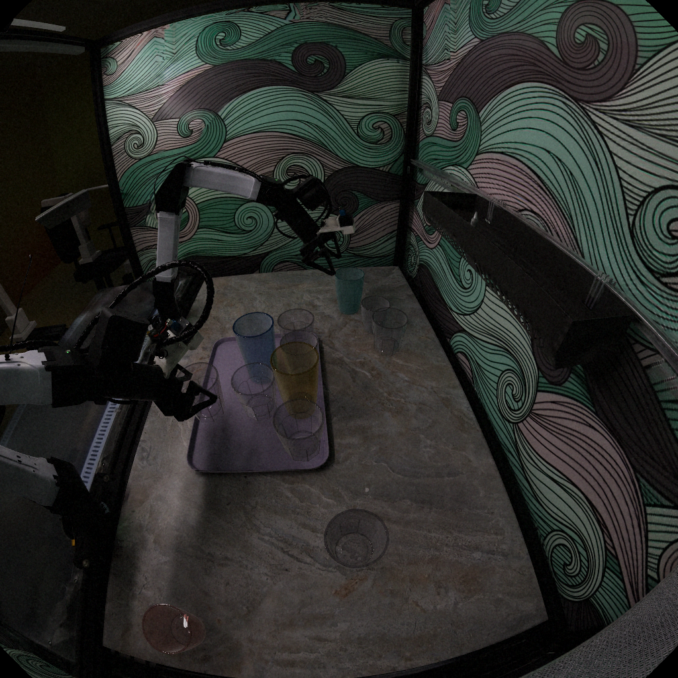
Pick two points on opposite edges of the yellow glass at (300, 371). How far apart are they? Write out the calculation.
Actual size ≈ 7.7 cm
Edges: (272, 371), (318, 372)
Size in pixels = √((318 - 272)² + (372 - 371)²) = 46 px
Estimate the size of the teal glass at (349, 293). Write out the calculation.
Actual size ≈ 13.2 cm
Edges: (349, 266), (349, 314)
Size in pixels = 314 - 266 = 48 px
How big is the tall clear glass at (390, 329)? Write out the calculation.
Actual size ≈ 11.5 cm
Edges: (390, 307), (390, 355)
Size in pixels = 355 - 307 = 48 px
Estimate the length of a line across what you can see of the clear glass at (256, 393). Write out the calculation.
Actual size ≈ 11.2 cm
Edges: (247, 363), (264, 419)
Size in pixels = √((264 - 247)² + (419 - 363)²) = 59 px
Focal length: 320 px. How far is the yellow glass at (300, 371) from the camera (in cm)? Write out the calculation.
Depth = focal length · actual size / size in pixels = 320 · 7.7 / 46 = 53.6 cm
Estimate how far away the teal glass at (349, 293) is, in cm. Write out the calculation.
Depth = focal length · actual size / size in pixels = 320 · 13.2 / 48 = 88.0 cm
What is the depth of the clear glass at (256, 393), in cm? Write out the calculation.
Depth = focal length · actual size / size in pixels = 320 · 11.2 / 59 = 60.7 cm
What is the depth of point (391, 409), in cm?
62.1
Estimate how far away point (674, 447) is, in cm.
18.5
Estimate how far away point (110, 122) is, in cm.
67.4
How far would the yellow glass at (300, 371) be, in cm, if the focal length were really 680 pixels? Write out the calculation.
Depth = focal length · actual size / size in pixels = 680 · 7.7 / 46 = 113.8 cm
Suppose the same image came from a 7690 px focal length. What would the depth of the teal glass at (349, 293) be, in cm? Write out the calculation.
Depth = focal length · actual size / size in pixels = 7690 · 13.2 / 48 = 2114.8 cm
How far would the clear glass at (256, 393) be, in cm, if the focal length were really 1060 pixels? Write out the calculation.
Depth = focal length · actual size / size in pixels = 1060 · 11.2 / 59 = 201.2 cm
